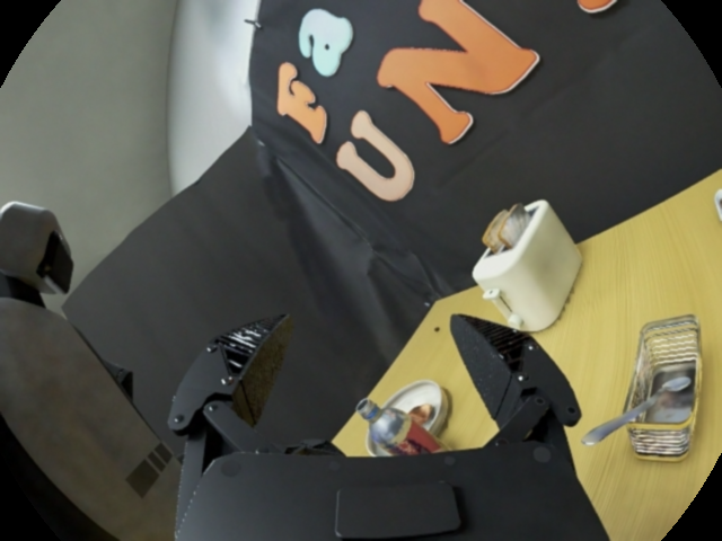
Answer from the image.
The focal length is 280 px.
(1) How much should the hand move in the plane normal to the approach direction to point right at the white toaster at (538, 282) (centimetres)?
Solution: 30.6 centimetres to the right / 7.5 centimetres down.
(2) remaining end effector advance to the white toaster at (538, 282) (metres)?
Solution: About 0.233 metres.
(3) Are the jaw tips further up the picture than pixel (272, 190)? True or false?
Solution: False.
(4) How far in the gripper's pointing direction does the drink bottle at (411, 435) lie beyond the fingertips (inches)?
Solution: About 3.5 inches.
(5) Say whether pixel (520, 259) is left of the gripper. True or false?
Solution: False.
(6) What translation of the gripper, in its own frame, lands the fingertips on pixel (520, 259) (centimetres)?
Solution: 26.3 centimetres to the right / 3.7 centimetres down / 24.1 centimetres forward.
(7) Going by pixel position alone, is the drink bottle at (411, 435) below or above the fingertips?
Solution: Below.
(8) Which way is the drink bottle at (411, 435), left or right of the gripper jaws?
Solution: Right.
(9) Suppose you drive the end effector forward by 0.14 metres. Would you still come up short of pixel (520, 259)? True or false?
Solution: True.
